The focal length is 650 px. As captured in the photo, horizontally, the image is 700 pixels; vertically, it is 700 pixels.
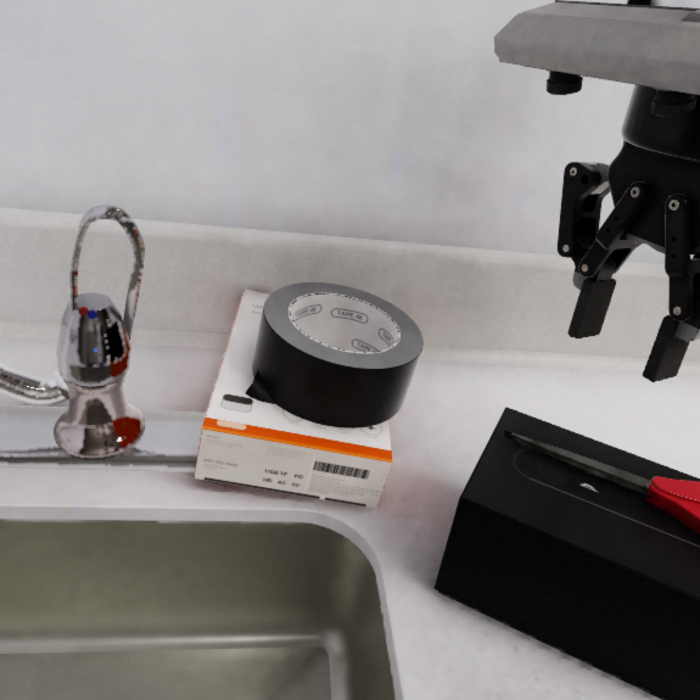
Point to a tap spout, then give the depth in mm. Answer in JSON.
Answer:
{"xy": [42, 395], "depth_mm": 418}

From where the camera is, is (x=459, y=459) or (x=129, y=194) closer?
(x=459, y=459)

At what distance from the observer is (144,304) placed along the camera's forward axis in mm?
570

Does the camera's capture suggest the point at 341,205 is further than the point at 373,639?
Yes

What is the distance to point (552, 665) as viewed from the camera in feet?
1.179

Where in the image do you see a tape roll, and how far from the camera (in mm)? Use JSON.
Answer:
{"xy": [350, 332], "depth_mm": 507}

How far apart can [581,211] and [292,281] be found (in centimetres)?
25.9

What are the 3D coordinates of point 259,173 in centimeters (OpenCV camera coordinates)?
(-7.5, -14.7, 54.0)

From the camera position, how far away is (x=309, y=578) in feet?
1.542

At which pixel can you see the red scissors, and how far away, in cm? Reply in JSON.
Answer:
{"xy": [692, 507], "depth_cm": 35.1}

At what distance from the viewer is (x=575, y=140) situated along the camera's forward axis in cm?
55.1

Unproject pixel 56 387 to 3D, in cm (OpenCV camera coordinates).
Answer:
(-18.8, 2.4, 42.1)

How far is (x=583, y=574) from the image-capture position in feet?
1.094

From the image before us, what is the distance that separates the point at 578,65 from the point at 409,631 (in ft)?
0.996

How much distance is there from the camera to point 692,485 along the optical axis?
0.364 meters

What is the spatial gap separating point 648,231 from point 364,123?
25.5 centimetres

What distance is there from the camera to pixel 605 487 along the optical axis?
1.215 feet

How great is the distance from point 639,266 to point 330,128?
321 millimetres

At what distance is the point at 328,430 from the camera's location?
1.417 ft
